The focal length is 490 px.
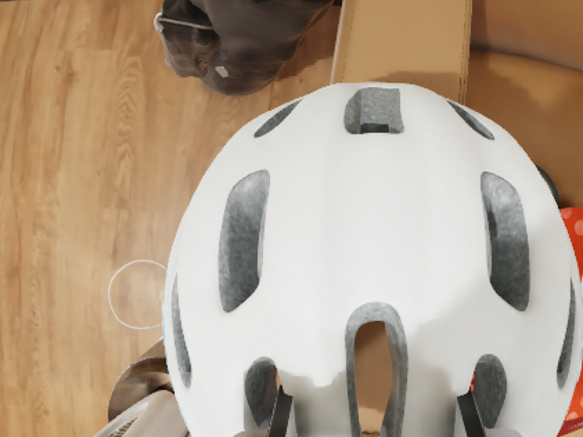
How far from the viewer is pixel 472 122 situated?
212mm

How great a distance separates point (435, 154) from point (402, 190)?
0.019 meters

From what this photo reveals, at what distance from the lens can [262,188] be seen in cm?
19.5

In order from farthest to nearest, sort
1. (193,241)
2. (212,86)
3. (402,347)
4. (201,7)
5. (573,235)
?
(212,86) → (201,7) → (573,235) → (193,241) → (402,347)

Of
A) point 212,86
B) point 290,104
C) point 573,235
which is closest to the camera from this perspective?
point 290,104

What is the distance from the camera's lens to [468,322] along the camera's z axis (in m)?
0.156

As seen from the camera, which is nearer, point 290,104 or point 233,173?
point 233,173

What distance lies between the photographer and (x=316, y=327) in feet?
0.530

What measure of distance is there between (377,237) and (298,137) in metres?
0.052

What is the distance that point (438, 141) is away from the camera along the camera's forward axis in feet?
0.584

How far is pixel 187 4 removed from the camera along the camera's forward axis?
705 mm

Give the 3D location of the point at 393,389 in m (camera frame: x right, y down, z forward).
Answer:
(0.038, 0.065, 0.175)

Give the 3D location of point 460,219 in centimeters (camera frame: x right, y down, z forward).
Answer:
(5.8, 0.0, 16.2)

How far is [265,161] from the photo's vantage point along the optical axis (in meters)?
0.197

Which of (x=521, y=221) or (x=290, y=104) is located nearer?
(x=521, y=221)

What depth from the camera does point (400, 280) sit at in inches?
6.40

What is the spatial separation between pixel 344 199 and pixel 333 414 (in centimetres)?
7.5

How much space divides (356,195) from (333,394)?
0.070 metres

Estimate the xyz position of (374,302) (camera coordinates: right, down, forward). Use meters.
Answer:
(0.028, 0.028, 0.163)

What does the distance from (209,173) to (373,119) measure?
7.4 centimetres

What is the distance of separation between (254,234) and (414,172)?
0.070 m

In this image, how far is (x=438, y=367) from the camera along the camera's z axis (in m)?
0.155
